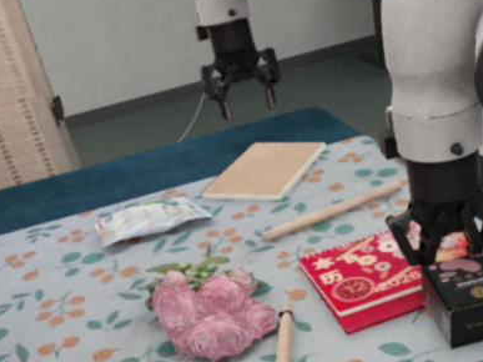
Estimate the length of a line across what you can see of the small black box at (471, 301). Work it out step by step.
Physical span ≈ 9.7 cm
Opposite edges: (460, 257), (481, 340)
Apparent span = √((481 - 460)² + (340 - 257)²) = 86 px
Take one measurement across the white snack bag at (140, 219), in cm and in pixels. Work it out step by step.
Physical span ≈ 15.9 cm
Opposite edges: (97, 231), (198, 205)
Apparent span = √((198 - 97)² + (231 - 205)²) = 104 px
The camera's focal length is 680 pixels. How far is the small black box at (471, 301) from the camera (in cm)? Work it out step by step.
Depth = focal length · physical span / apparent span = 680 · 9.7 / 86 = 76.7 cm
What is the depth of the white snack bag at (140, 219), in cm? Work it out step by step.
Depth = focal length · physical span / apparent span = 680 · 15.9 / 104 = 104.0 cm
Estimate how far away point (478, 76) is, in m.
0.544
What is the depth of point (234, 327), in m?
0.736
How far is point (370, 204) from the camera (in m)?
1.024
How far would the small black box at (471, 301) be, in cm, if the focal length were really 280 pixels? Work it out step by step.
Depth = focal length · physical span / apparent span = 280 · 9.7 / 86 = 31.6 cm
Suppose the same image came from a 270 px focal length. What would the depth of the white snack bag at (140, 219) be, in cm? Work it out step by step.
Depth = focal length · physical span / apparent span = 270 · 15.9 / 104 = 41.3 cm
